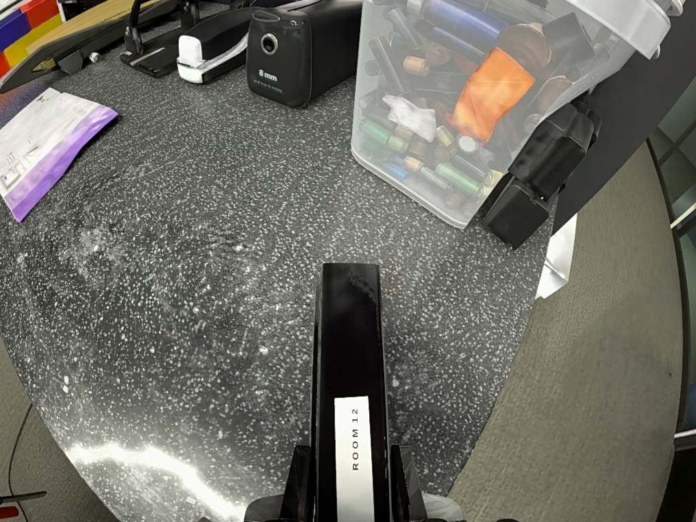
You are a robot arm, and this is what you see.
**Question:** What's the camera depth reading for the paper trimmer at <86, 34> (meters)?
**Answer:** 0.315 m

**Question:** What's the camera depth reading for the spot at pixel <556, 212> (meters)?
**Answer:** 0.459 m

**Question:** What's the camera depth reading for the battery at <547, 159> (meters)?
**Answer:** 0.190 m

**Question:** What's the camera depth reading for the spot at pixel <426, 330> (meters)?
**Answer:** 0.214 m

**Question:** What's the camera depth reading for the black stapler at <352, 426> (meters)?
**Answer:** 0.100 m

